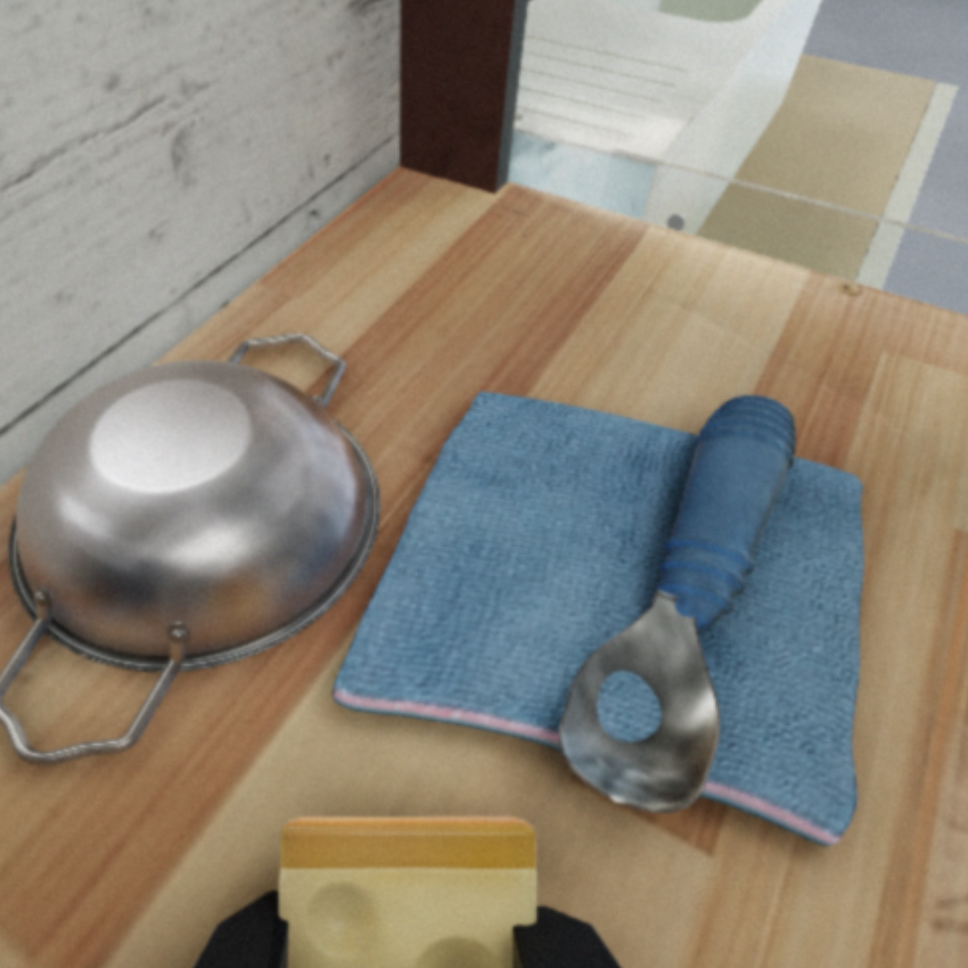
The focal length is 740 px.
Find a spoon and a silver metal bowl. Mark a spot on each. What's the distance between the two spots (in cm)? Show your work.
Spoon: at (664, 656), depth ≈ 16.0 cm
Silver metal bowl: at (167, 561), depth ≈ 15.9 cm
Offset across the image ≈ 10.9 cm
Depth offset = 16.0 - 15.9 = 0.1 cm
Straight-line distance = sqrt(offset across the image^2 + depth offset^2) = sqrt(10.9^2 + 0.1^2) = 10.9 cm
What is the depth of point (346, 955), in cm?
10.5
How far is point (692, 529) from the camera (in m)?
0.170
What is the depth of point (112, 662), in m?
0.169
